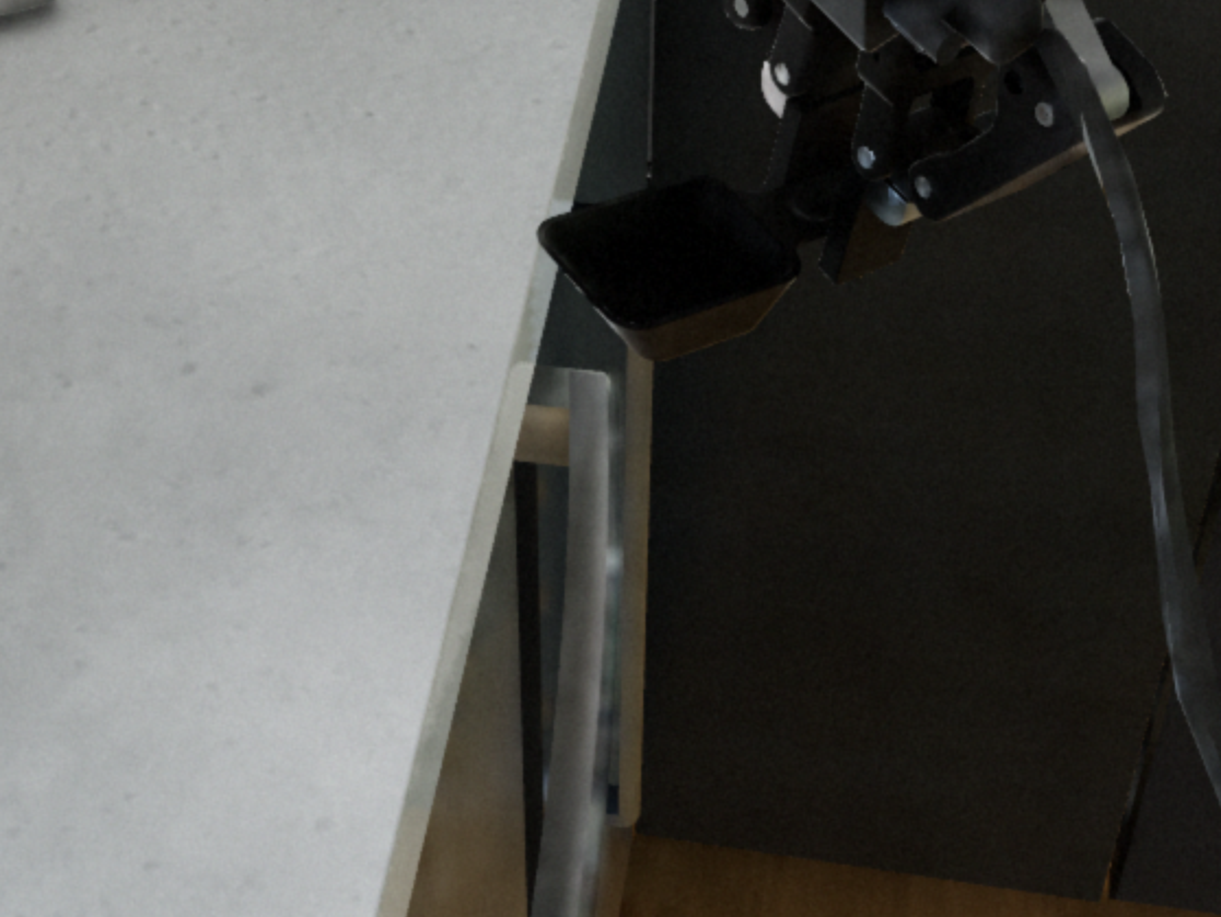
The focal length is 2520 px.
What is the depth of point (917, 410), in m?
1.213
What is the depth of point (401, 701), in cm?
59.5
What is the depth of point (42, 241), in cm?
71.2
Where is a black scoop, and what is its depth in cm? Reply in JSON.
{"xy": [690, 285], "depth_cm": 60.0}
